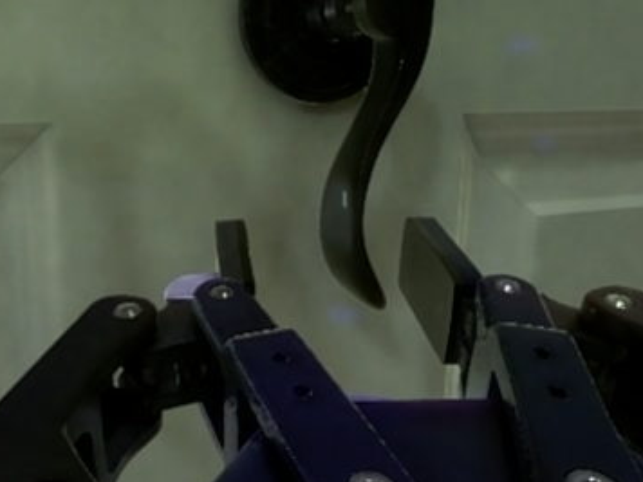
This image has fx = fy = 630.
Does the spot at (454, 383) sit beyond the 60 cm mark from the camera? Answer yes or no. no
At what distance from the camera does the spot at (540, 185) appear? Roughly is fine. around 32 cm
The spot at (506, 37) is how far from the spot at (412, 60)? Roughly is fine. around 11 cm
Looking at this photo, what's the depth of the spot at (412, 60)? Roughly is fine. around 20 cm
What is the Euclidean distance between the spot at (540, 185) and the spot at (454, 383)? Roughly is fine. around 10 cm
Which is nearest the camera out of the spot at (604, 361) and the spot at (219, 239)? the spot at (604, 361)
